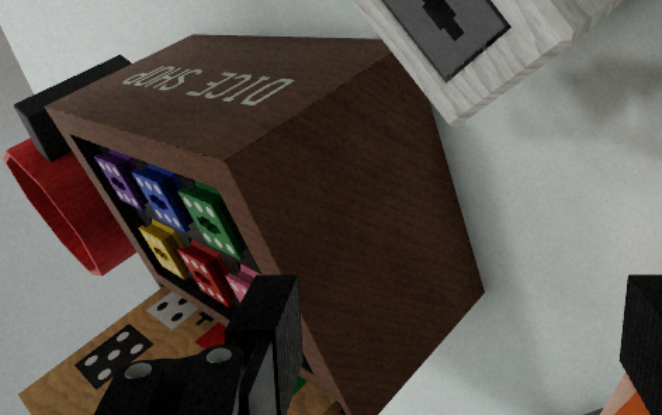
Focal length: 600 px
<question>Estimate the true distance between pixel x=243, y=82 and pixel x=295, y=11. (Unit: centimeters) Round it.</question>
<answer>5 cm</answer>
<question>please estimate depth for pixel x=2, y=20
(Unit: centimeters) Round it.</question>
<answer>63 cm</answer>
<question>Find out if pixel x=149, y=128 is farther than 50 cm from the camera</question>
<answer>no</answer>
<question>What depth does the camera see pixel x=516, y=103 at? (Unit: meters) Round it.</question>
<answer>0.19 m</answer>
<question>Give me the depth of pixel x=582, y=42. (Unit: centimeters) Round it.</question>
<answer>16 cm</answer>
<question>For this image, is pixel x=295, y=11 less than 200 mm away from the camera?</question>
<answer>no</answer>
